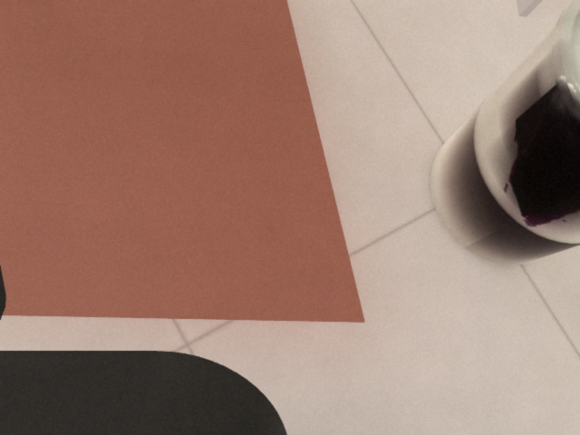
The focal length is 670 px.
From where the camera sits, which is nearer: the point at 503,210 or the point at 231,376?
the point at 231,376

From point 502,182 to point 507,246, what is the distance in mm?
155

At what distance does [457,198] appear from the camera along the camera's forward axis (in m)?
1.131

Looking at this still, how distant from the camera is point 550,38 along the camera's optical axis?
889 mm

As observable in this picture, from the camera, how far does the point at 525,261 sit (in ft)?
3.881

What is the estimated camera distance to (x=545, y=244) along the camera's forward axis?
1063mm

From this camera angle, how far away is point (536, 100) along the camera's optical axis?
89.0 centimetres

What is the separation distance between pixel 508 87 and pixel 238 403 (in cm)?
102.4

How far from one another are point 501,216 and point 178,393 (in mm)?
1078

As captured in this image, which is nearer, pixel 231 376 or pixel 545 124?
pixel 231 376

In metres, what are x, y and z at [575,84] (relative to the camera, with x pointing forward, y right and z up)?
(0.823, 0.353, 0.164)

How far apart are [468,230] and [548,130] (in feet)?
0.999

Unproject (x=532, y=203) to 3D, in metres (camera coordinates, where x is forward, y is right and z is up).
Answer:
(0.976, 0.355, 0.021)

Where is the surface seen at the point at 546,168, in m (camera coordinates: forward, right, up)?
(0.910, 0.350, 0.067)

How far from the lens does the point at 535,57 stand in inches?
36.12

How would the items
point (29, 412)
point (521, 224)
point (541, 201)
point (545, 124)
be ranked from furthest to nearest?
point (521, 224) → point (541, 201) → point (545, 124) → point (29, 412)

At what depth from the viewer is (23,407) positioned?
2.7cm

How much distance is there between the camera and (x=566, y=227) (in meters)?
0.985

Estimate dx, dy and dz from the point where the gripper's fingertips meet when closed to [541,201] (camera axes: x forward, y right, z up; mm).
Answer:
(848, 361, 31)

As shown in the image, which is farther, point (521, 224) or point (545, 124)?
point (521, 224)

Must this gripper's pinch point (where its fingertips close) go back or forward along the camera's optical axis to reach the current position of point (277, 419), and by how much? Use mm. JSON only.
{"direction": "back", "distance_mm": 81}

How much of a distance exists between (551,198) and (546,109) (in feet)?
0.455

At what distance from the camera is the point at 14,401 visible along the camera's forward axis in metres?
0.028

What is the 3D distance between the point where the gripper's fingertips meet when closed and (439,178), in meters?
1.109

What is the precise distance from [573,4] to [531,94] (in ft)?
0.407

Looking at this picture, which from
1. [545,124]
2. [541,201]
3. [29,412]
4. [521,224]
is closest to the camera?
[29,412]
